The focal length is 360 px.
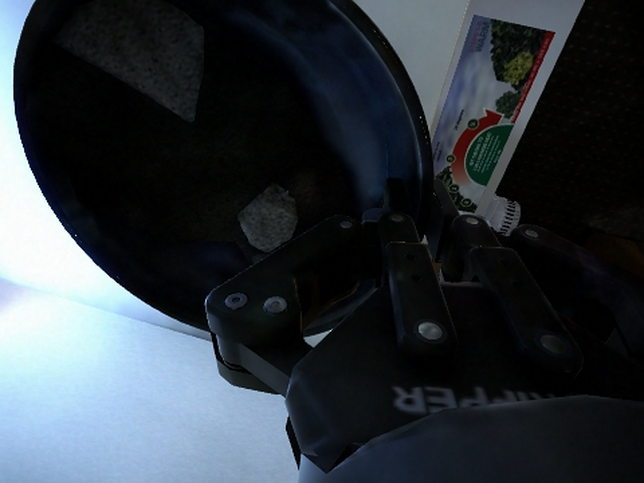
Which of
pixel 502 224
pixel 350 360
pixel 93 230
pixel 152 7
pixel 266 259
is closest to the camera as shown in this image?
pixel 350 360

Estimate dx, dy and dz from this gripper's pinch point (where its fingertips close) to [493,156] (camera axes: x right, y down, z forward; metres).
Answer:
(0.146, -0.073, 0.218)

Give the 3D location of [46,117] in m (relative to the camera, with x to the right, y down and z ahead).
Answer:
(-0.127, -0.057, 0.174)

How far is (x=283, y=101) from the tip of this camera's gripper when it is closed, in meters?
0.078

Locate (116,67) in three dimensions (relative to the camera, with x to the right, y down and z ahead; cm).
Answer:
(-8.4, -7.2, 15.3)

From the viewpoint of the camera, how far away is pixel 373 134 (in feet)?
0.598

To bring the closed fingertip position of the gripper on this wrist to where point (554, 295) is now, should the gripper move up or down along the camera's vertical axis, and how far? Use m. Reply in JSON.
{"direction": "down", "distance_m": 0.039}

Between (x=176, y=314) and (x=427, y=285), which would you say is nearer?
(x=427, y=285)

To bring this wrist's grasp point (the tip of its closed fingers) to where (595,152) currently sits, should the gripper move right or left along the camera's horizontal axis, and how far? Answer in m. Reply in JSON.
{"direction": "right", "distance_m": 0.663}

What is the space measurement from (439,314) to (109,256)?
19.6cm

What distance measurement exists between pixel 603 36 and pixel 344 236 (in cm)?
100.9

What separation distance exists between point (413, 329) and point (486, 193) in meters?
0.383

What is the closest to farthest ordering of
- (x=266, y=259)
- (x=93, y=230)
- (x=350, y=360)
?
(x=350, y=360), (x=266, y=259), (x=93, y=230)

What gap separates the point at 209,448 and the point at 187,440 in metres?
0.021

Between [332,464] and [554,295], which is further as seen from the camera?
[554,295]

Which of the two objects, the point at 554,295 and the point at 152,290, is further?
the point at 152,290

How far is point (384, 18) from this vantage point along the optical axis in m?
0.202

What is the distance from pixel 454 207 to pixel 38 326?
0.432 meters

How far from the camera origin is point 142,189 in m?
0.217

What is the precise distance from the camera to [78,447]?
0.298 metres

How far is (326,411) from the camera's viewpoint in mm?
67

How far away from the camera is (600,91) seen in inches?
32.49

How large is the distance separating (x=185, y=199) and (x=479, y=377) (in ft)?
0.641

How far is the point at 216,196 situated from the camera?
22.0 cm

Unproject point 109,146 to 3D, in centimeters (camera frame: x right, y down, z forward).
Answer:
(-11.5, -5.1, 20.2)

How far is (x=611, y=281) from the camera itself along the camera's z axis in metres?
0.096

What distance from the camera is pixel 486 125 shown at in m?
0.371
